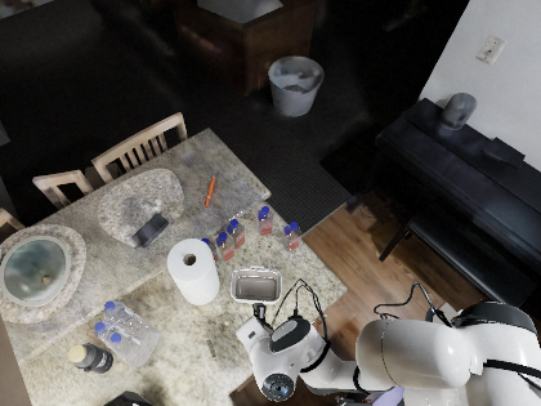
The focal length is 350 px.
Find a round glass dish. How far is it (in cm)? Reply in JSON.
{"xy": [44, 261], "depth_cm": 128.2}
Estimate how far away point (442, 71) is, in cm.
188.6
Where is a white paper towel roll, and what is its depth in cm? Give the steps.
Location: (192, 268)
Opposite edges: (174, 278), (215, 265)
Apparent size = √((215 - 174)² + (278 - 265)²) = 43 px
True size ≈ 13.8 cm
Depth = focal length × true size / apparent size = 350 × 13.8 / 43 = 112.3 cm
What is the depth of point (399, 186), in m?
2.52
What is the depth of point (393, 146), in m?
1.92
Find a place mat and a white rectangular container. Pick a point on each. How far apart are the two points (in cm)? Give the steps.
Place mat: pixel (120, 219), depth ≈ 139.3 cm
White rectangular container: pixel (244, 286), depth ≈ 133.8 cm
Gap across the image ≈ 55.6 cm
Depth gap = 139.3 - 133.8 = 5.5 cm
Distance = √(gap across the image² + depth gap²) = √(55.6² + 5.5²) = 55.9 cm
